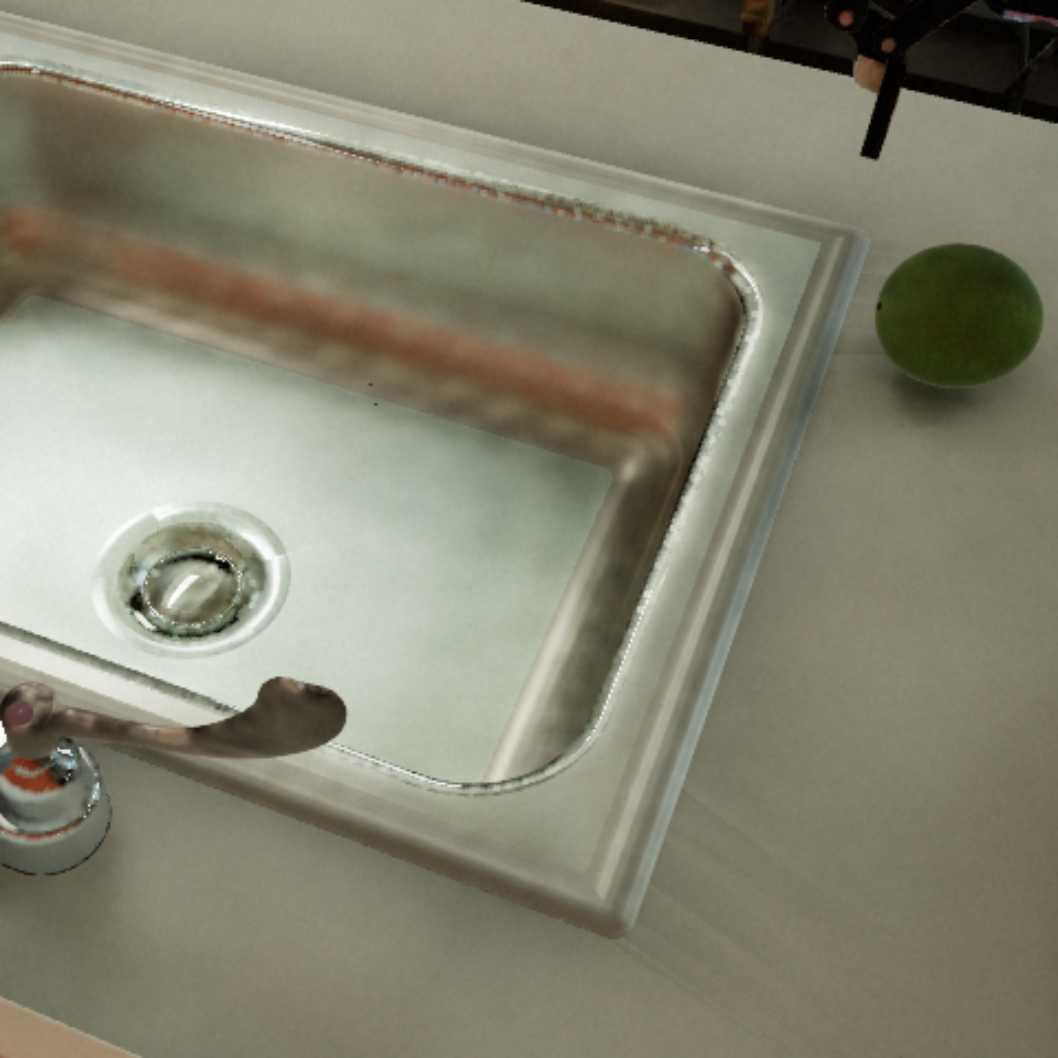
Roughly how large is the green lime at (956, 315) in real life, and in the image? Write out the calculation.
True span ~ 6.3 cm
Edges: (875, 315), (1044, 315)
Span in the image = 1044 - 875 = 169 px
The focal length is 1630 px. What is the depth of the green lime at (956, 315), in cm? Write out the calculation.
Depth = focal length * true span / span in the image = 1630 * 6.3 / 169 = 60.8 cm
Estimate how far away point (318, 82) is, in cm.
80.0
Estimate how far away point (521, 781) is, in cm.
54.9
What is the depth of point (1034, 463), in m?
0.638
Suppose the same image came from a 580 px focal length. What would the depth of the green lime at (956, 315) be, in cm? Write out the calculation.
Depth = focal length * true span / span in the image = 580 * 6.3 / 169 = 21.6 cm
